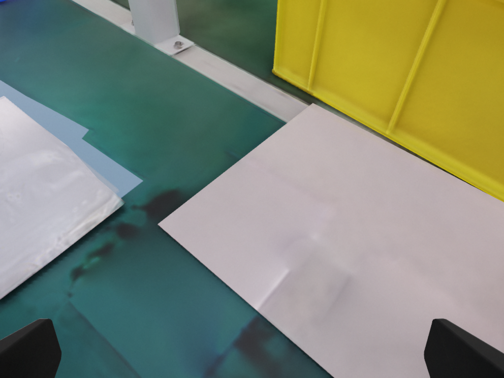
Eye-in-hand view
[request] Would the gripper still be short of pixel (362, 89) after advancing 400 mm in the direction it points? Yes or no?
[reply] no
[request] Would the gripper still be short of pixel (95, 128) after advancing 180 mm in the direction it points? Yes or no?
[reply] yes
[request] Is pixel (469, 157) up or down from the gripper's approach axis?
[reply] down
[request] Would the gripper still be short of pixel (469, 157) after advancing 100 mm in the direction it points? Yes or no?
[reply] yes
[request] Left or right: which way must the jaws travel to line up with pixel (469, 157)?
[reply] right
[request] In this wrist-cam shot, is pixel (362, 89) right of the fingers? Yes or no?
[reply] yes
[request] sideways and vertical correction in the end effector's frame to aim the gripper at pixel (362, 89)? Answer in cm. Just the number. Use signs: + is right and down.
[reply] (10.7, -1.9)
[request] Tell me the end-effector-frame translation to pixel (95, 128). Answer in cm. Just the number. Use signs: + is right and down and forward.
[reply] (-14.5, 1.4, 26.3)
